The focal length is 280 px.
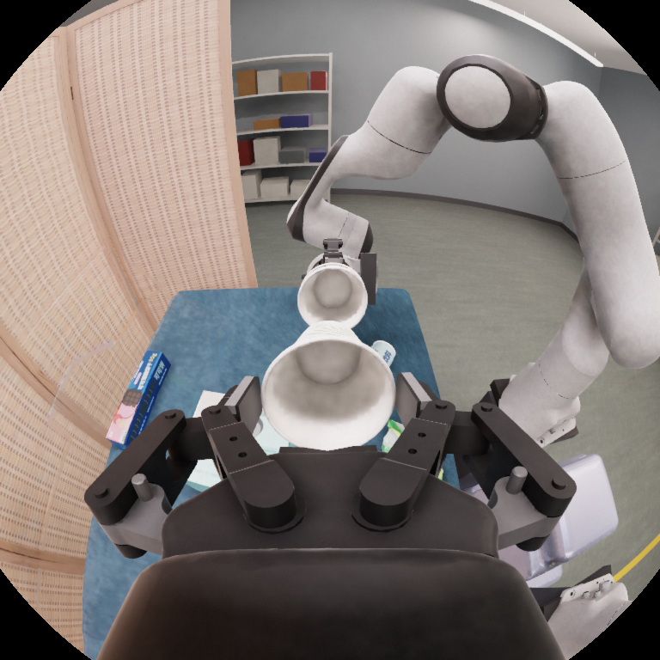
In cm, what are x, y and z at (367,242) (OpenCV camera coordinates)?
(7.4, -17.4, 53.8)

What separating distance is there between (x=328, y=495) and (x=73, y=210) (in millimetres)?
978

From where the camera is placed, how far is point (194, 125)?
22.59 inches

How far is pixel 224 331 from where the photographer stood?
0.664m

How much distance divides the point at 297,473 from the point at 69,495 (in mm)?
1033

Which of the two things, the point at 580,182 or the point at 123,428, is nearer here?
the point at 580,182

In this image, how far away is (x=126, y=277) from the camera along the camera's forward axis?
0.841 metres

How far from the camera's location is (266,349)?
627 millimetres

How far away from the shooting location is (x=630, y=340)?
0.611 ft

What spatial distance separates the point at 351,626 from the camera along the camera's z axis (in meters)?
0.014

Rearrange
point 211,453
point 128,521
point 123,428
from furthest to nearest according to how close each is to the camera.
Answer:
point 123,428 → point 211,453 → point 128,521

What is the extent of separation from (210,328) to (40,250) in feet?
1.859

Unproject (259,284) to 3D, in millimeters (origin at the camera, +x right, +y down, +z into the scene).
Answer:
(-518, -333, 2013)

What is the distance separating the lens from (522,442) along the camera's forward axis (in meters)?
0.072

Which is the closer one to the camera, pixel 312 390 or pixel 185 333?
pixel 312 390

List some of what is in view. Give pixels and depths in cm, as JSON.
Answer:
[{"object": "paper cup", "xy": [346, 290], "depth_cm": 36.1}]

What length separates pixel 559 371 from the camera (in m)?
0.347

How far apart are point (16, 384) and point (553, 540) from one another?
49.58 inches
